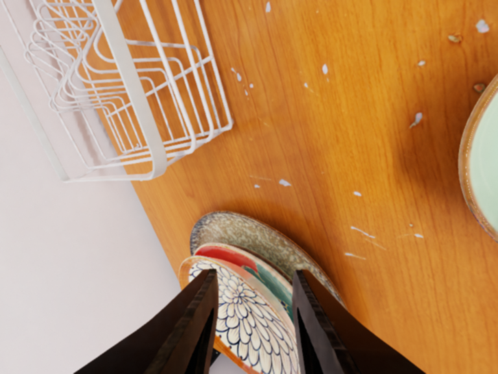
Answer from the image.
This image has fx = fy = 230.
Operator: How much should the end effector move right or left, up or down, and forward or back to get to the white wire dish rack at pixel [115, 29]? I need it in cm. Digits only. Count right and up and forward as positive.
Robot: (-8, 10, 8)
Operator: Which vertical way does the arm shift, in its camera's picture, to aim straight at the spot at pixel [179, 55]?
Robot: up
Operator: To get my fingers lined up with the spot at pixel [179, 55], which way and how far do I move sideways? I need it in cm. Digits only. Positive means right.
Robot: -9
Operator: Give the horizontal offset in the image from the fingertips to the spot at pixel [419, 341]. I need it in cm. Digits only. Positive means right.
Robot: 16
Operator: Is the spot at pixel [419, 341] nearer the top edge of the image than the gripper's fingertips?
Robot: no
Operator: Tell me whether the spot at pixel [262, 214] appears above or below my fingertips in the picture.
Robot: above
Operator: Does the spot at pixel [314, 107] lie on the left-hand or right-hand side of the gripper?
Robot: right
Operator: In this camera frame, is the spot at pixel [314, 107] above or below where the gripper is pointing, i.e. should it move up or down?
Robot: up
